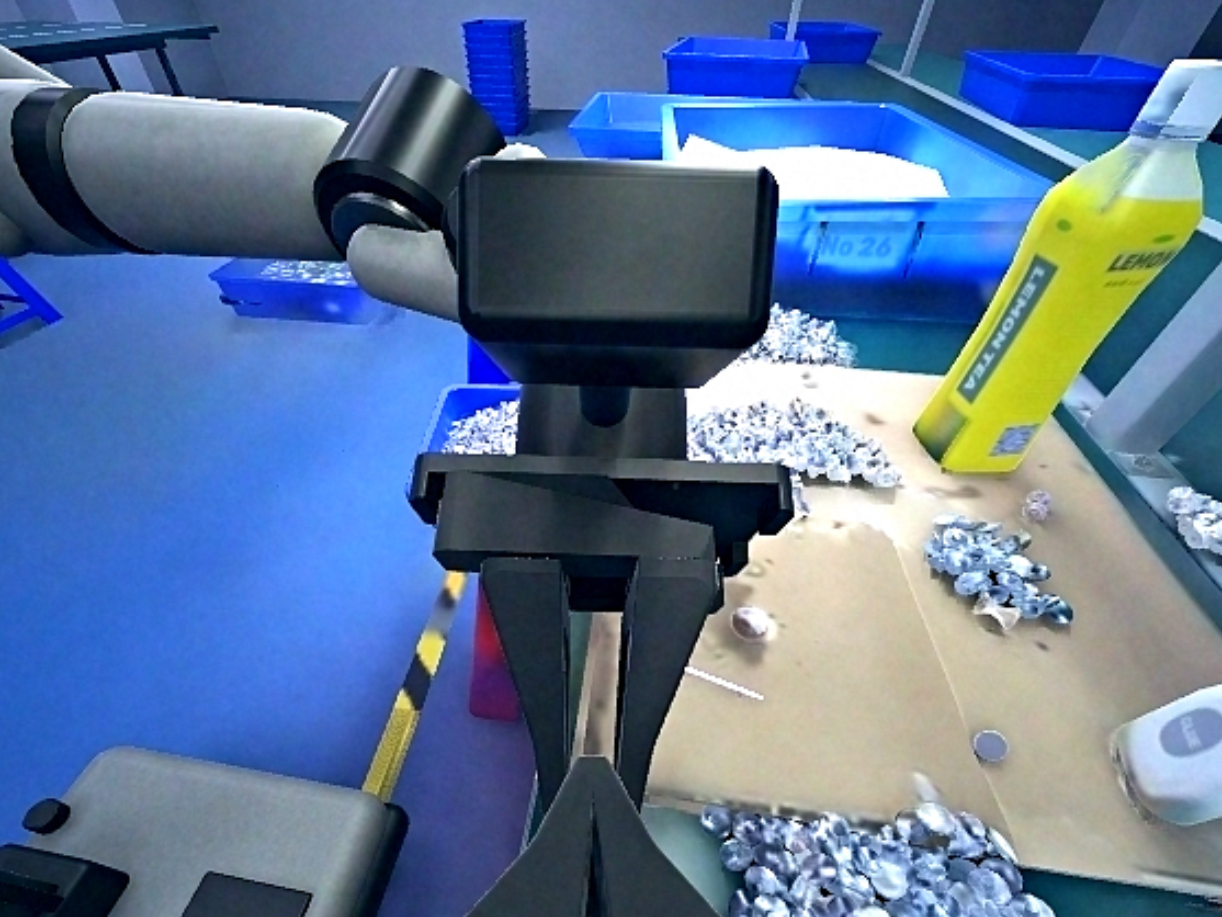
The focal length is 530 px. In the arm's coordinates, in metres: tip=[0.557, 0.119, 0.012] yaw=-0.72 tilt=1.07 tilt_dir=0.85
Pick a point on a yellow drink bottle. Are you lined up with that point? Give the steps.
Yellow drink bottle: pixel (1001, 371)
Going straight down, the gripper lands at: (589, 822)
Offset right in the image ≈ 0.268 m
Offset up in the image ≈ 0.284 m
Image right, in the arm's axes = (cos(yaw), sin(yaw)) = (cos(-0.72), sin(-0.72)) = (0.752, -0.659)
Image up, in the arm's axes = (-sin(yaw), cos(yaw)) = (0.659, 0.752)
Move = offset right · image right + offset up · image up = 0.268 · (0.752, -0.659) + 0.284 · (0.659, 0.752) = (0.389, 0.037) m
Goal = tip + move = (0.557, 0.119) + (0.389, 0.037) = (0.946, 0.156) m
Length of the move = √(0.389² + 0.037²) = 0.391 m
Lined up (within 0.02 m)? 0.391 ≥ 0.02, so no
